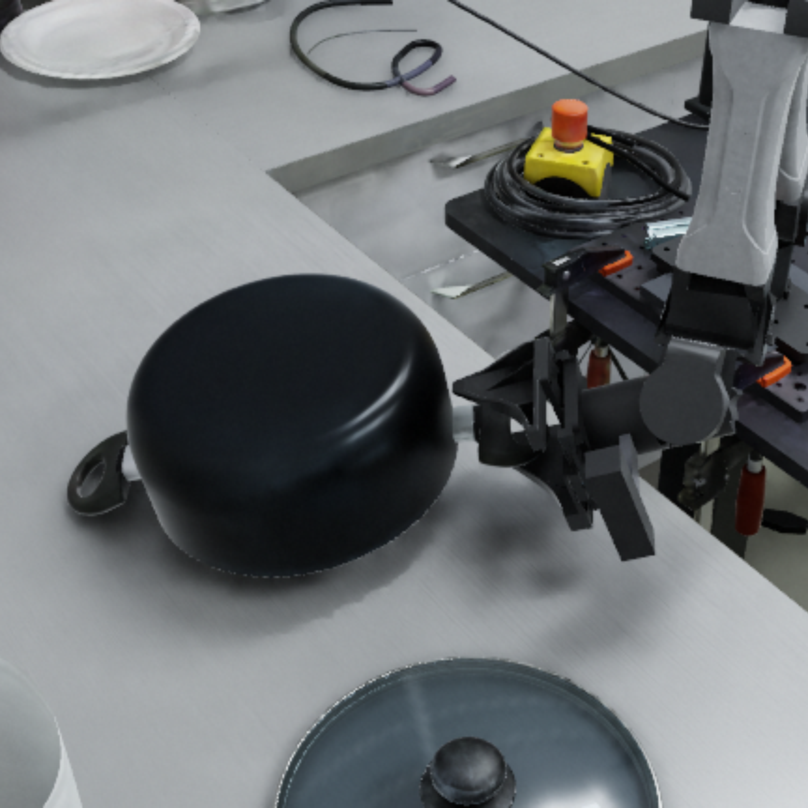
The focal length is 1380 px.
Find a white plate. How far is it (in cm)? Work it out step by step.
Position in the image: (163, 36)
Endpoints: (0, 39), (197, 39)
Apparent size = 197 - 0 = 197 px
True size ~ 23.7 cm
Distance = focal length * true size / apparent size = 1380 * 23.7 / 197 = 166.0 cm
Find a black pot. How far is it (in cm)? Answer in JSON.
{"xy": [270, 451], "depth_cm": 95.0}
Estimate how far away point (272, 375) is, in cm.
100.7
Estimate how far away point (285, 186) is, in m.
1.53
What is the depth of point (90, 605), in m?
1.01
